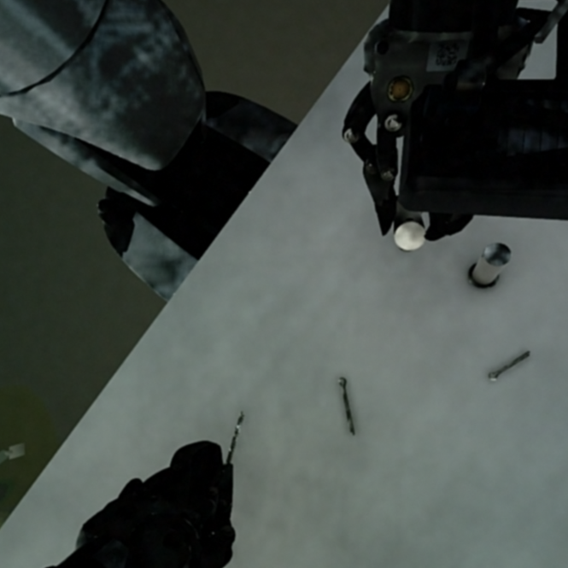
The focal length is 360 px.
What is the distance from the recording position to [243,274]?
1.415ft

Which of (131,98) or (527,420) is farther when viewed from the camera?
(131,98)

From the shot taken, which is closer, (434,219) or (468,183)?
(468,183)

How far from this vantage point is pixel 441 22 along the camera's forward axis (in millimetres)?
150

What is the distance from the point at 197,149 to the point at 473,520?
0.87m

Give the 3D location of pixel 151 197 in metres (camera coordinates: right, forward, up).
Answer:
(-0.279, 0.761, 0.183)

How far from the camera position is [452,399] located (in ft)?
1.07

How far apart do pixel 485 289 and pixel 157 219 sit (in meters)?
0.89

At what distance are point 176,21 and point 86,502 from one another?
0.61 m

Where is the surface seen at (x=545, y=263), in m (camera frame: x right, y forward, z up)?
(0.244, 0.326, 0.019)

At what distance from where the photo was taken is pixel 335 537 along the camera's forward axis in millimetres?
330

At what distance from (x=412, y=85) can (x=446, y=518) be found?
336 mm

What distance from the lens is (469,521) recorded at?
0.30 metres

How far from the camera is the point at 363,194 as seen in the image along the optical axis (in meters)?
0.40

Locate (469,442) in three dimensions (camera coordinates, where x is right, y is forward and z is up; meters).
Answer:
(0.164, 0.312, -0.140)

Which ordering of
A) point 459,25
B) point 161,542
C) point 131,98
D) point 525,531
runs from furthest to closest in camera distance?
point 131,98 > point 525,531 > point 161,542 > point 459,25

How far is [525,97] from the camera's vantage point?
0.339ft

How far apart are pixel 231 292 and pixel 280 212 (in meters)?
0.12

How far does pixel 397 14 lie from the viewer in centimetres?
16.2

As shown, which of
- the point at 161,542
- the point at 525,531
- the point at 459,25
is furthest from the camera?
the point at 525,531

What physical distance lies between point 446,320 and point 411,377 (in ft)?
0.21

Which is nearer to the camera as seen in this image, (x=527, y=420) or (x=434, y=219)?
(x=434, y=219)

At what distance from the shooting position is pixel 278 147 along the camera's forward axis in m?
0.90
